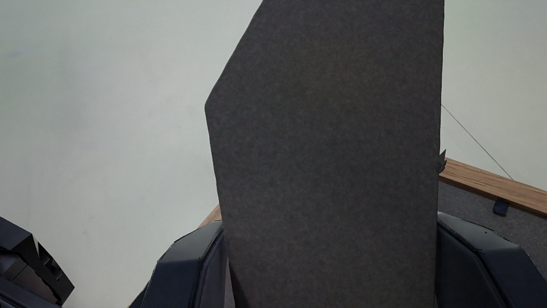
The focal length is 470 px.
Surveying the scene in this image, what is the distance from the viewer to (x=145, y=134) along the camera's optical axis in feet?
1.167

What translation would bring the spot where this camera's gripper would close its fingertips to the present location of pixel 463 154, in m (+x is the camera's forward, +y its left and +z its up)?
(0.204, -0.114, 0.015)

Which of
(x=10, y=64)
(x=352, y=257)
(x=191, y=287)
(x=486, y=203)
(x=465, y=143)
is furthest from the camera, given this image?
(x=10, y=64)

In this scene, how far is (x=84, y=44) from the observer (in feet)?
1.539

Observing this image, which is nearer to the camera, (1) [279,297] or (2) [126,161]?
(1) [279,297]

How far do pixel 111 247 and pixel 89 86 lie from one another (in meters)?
0.185

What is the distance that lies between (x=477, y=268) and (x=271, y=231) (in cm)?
3.6

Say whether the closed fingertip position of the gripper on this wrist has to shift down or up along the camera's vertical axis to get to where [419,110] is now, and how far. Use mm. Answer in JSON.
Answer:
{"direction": "up", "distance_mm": 24}

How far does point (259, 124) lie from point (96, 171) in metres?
0.271

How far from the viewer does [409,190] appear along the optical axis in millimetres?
88

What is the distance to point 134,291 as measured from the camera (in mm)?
257

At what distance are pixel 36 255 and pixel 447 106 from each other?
291 mm

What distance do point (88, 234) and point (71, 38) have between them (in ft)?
0.888

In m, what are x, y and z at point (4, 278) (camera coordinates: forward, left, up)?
(0.135, 0.078, -0.036)

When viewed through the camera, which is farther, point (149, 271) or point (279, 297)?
point (149, 271)

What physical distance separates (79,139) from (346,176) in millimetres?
315

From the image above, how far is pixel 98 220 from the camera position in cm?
29.7

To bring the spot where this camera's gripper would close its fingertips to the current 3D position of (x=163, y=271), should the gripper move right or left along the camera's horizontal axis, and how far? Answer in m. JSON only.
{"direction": "left", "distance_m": 0.028}

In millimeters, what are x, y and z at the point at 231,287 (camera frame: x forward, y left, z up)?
(136, 12, -39)

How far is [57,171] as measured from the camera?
33.4cm

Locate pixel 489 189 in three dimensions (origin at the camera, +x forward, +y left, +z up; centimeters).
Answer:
(15.1, -6.9, -1.1)

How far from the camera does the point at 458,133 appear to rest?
1.067 feet

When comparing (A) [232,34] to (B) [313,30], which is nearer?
(B) [313,30]

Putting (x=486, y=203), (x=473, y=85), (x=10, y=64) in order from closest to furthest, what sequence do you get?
1. (x=486, y=203)
2. (x=473, y=85)
3. (x=10, y=64)

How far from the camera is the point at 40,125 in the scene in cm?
37.6

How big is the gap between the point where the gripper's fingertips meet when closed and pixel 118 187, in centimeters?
24.1

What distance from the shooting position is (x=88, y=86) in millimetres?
411
